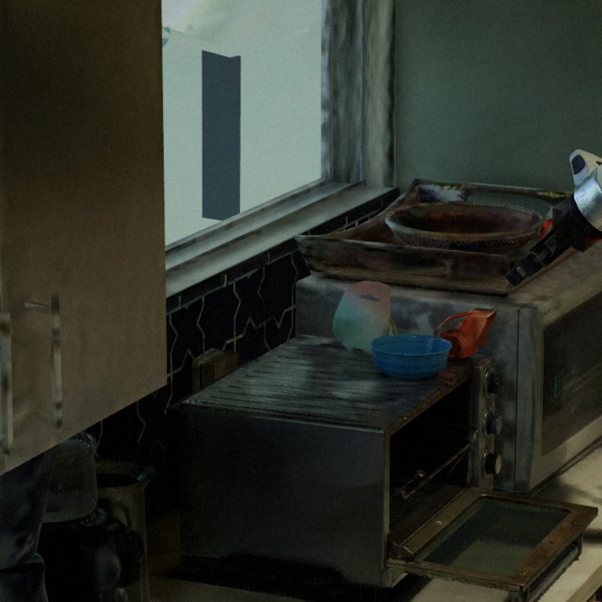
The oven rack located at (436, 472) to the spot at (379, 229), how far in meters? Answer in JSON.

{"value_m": 0.76}

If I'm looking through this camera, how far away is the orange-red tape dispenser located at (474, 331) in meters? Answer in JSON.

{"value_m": 3.44}

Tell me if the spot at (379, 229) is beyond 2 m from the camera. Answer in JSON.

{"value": true}

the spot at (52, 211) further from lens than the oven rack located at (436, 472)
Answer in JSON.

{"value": false}

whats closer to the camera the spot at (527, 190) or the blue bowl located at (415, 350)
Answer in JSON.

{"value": "blue bowl located at (415, 350)"}

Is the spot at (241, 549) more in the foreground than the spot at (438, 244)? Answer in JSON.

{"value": true}

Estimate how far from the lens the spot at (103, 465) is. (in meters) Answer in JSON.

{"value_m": 3.24}

